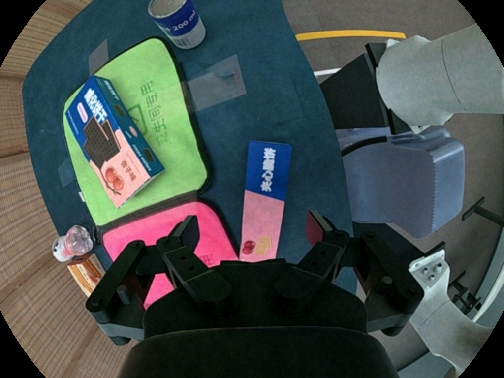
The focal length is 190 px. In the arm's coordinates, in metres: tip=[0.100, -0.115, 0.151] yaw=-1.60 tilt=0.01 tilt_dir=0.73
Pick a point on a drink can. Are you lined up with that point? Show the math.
Drink can: at (179, 30)
Going straight down, the gripper lands at: (252, 189)
Offset right in the image ≈ -0.084 m
Offset up in the image ≈ 0.220 m
Image right, in the arm's axes = (cos(yaw), sin(yaw)) = (cos(-1.60), sin(-1.60)) = (-0.029, -1.000)
Image up, in the arm's axes = (-sin(yaw), cos(yaw)) = (1.000, -0.029)
Move = offset right × image right + offset up × image up = -0.084 × (-0.029, -1.000) + 0.220 × (1.000, -0.029) = (0.222, 0.078) m
Goal = tip + move = (0.100, -0.115) + (0.222, 0.078) = (0.322, -0.037) m
Length of the move = √(0.222² + 0.078²) = 0.235 m
Lined up (within 0.02 m)? 0.235 ≥ 0.02, so no
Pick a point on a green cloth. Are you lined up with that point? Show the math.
Green cloth: at (153, 75)
Going straight down, the gripper lands at: (252, 189)
Offset right in the image ≈ -0.151 m
Offset up in the image ≈ 0.185 m
Image right, in the arm's axes = (cos(yaw), sin(yaw)) = (cos(-1.60), sin(-1.60)) = (-0.029, -1.000)
Image up, in the arm's axes = (-sin(yaw), cos(yaw)) = (1.000, -0.029)
Move = offset right × image right + offset up × image up = -0.151 × (-0.029, -1.000) + 0.185 × (1.000, -0.029) = (0.189, 0.146) m
Goal = tip + move = (0.100, -0.115) + (0.189, 0.146) = (0.289, 0.031) m
Length of the move = √(0.189² + 0.146²) = 0.239 m
Lined up (within 0.02 m)? 0.239 ≥ 0.02, so no
